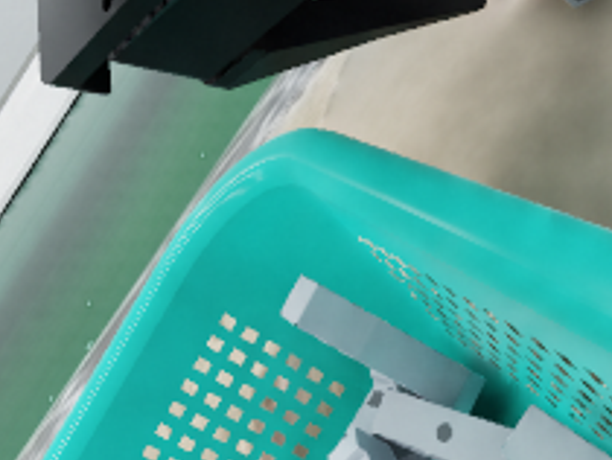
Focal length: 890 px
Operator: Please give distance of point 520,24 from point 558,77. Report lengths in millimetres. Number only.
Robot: 29
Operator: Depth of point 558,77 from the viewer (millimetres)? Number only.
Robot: 205
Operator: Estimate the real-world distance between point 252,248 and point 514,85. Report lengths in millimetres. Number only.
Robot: 79
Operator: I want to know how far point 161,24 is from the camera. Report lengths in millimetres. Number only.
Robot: 155
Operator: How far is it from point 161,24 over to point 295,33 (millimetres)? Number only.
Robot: 30
